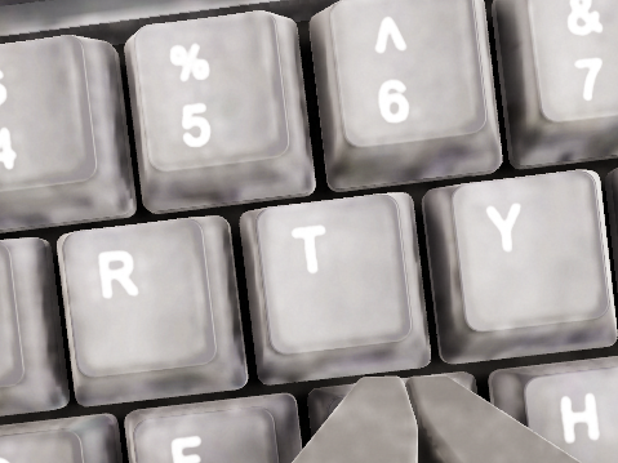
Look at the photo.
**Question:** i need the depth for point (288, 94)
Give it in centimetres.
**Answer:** 11.2 centimetres.

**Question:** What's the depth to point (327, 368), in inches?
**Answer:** 4.5 inches.

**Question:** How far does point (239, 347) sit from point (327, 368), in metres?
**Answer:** 0.009 metres.

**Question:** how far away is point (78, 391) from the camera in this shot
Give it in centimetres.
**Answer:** 11.5 centimetres.

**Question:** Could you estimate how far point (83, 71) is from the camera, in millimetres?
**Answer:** 111 millimetres.

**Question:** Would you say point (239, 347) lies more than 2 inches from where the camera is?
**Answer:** Yes.

